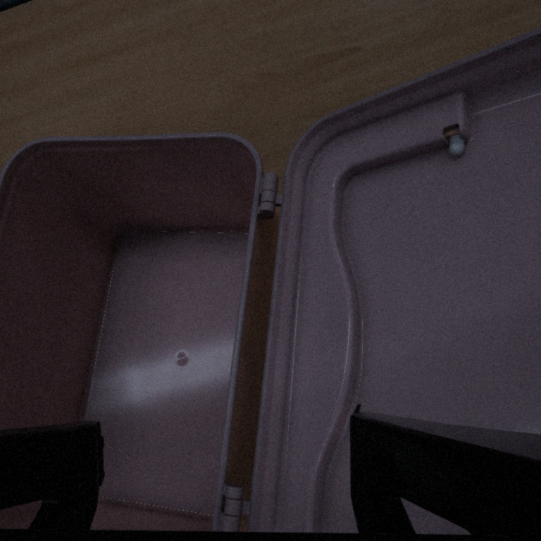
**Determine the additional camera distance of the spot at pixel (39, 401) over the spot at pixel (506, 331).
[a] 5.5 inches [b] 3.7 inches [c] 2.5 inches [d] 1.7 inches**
a

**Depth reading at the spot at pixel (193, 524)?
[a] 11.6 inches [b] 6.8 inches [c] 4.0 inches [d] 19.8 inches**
a

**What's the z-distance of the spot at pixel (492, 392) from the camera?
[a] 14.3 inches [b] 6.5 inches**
b

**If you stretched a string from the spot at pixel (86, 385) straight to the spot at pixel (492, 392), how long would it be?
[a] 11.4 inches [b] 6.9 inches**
a

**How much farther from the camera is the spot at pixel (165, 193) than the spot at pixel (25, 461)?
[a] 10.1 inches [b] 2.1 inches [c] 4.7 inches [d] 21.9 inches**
a

